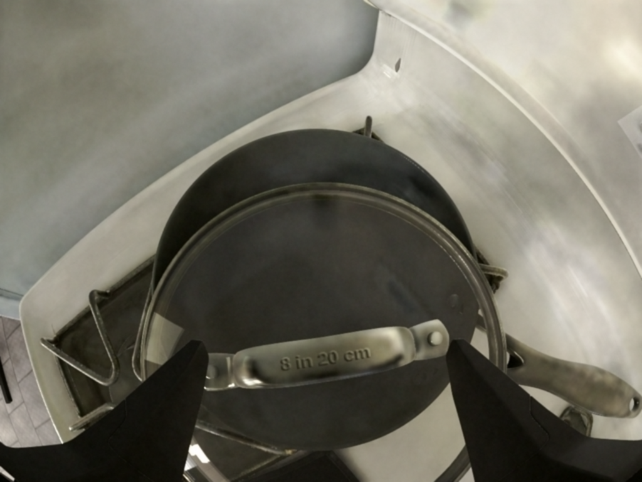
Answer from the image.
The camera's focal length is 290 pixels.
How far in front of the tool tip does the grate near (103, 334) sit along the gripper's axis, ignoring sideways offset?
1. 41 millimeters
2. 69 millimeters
2
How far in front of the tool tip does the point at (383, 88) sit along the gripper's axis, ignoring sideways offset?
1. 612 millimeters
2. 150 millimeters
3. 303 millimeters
3
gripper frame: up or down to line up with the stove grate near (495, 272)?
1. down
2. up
1
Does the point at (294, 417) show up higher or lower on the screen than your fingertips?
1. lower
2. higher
1
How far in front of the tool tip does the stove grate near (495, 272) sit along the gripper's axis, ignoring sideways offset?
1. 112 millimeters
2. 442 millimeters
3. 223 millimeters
1
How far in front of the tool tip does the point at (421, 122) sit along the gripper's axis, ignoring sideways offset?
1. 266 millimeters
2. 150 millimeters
1
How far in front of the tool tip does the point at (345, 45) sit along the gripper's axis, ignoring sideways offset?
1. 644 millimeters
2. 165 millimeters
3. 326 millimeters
3
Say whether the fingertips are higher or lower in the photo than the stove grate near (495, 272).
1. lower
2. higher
1
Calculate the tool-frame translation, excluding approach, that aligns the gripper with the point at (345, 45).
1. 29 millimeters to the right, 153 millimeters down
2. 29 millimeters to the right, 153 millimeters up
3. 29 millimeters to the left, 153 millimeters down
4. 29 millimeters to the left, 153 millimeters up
2
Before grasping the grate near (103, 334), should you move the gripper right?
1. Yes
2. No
2
